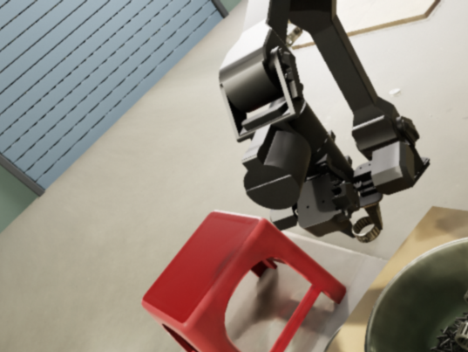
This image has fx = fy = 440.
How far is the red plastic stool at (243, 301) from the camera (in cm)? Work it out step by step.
Real span ≈ 29.7 cm
Edges: (179, 250), (290, 339)
Span in the image = √((290 − 179)² + (339 − 250)²) = 142 px
Depth = focal length × real span ÷ span in the image = 440 × 29.7 ÷ 142 = 92.0 cm
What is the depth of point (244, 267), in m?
0.82
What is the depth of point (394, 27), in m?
1.77
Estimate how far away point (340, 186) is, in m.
0.46
